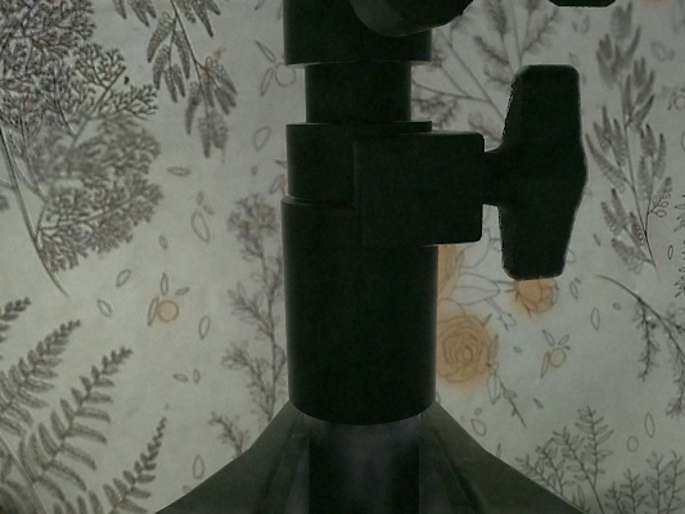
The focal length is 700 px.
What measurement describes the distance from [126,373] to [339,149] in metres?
0.176

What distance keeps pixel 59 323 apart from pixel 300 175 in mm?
168

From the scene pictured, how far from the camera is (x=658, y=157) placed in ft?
0.979

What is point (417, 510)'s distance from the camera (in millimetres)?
116

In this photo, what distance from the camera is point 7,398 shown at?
0.235 m

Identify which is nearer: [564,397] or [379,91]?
[379,91]

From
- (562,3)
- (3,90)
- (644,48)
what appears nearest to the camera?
(562,3)

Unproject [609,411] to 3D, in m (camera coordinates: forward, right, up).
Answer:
(0.302, 0.114, -0.066)

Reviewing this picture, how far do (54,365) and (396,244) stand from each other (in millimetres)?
180

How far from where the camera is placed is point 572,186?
0.112m

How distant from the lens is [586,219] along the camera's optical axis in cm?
29.1

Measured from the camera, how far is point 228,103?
9.75 inches

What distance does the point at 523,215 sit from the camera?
113 mm

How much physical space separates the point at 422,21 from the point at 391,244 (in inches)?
1.25

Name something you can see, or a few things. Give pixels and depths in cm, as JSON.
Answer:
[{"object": "tripod stand", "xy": [352, 136], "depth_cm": 9.6}]

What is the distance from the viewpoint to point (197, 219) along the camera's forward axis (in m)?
0.248

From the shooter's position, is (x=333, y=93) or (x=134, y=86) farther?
(x=134, y=86)

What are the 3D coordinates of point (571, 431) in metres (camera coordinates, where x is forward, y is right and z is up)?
(0.297, 0.096, -0.073)
